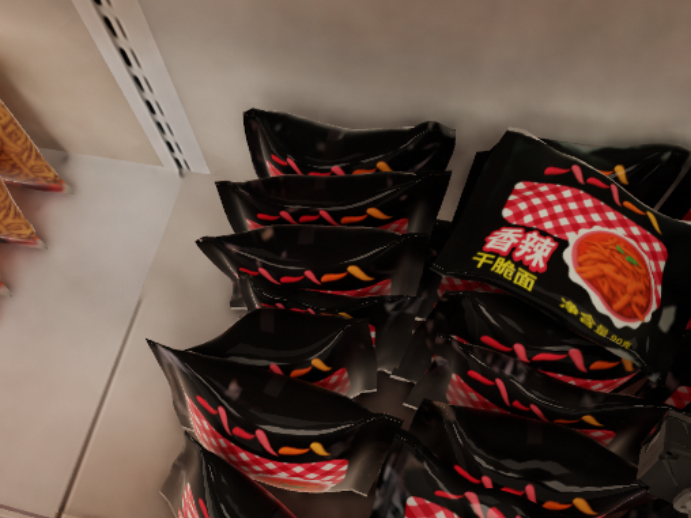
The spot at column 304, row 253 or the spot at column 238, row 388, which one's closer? the spot at column 238, row 388
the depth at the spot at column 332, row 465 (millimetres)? approximately 279 millimeters
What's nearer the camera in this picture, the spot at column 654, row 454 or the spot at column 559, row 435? the spot at column 654, row 454
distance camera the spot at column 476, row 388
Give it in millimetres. approximately 295 millimeters
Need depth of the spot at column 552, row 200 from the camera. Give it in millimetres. approximately 306 millimeters
